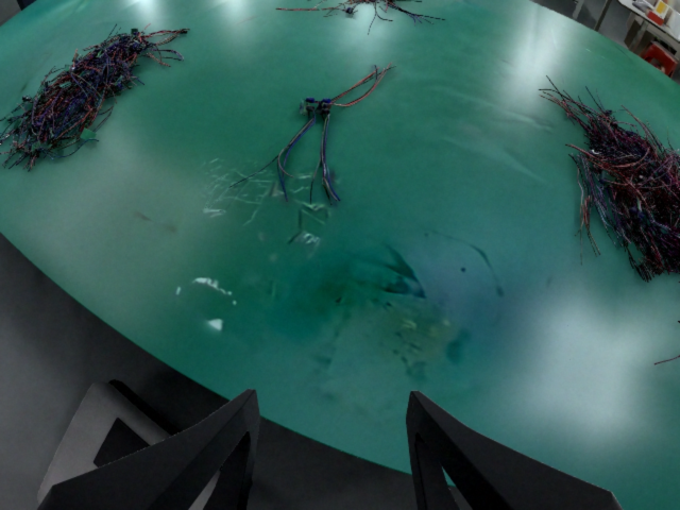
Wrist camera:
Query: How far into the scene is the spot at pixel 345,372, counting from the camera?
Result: Roughly 257 mm from the viewpoint.
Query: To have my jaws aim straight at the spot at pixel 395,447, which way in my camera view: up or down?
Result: Down.
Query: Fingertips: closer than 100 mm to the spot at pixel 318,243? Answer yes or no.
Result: no
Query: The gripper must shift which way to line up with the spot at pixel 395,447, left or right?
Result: right
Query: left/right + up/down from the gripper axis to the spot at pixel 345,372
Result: Go 8 mm right and 85 mm down.
